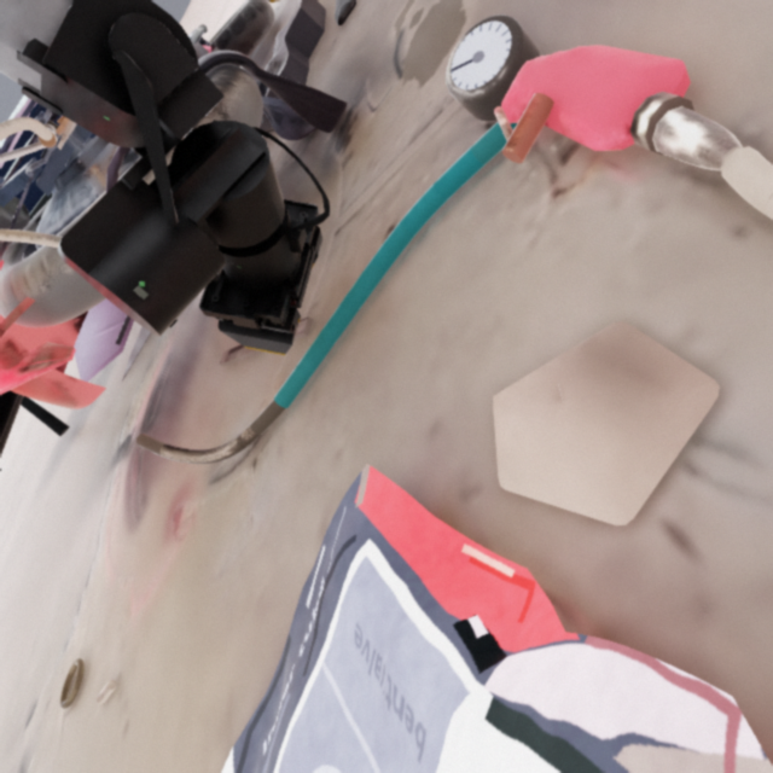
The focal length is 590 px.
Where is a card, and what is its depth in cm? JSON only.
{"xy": [617, 388], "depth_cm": 25.4}
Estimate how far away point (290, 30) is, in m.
0.958
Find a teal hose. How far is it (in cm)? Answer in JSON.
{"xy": [308, 366], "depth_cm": 49.9}
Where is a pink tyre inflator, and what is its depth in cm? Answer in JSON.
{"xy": [592, 99], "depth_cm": 30.7}
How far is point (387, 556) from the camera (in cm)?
28.5
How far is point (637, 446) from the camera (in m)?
0.237
